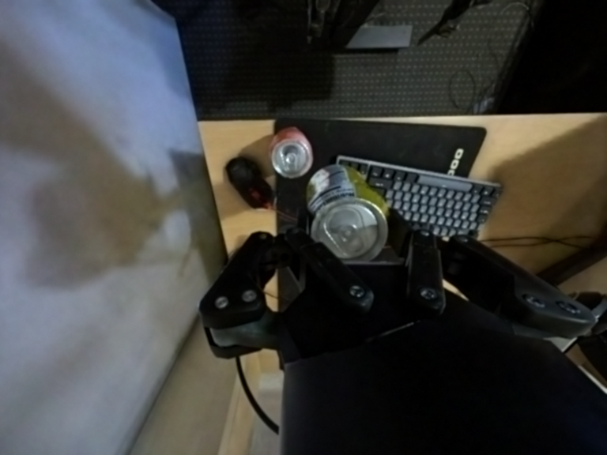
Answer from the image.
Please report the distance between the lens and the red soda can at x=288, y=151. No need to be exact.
Approx. 30 centimetres
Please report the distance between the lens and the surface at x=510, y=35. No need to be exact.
Approx. 92 centimetres
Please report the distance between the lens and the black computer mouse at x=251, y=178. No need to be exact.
Approx. 40 centimetres
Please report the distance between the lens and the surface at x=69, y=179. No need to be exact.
Approx. 46 centimetres
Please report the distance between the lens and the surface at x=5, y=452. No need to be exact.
Approx. 36 centimetres
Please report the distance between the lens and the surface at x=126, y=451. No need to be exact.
Approx. 60 centimetres
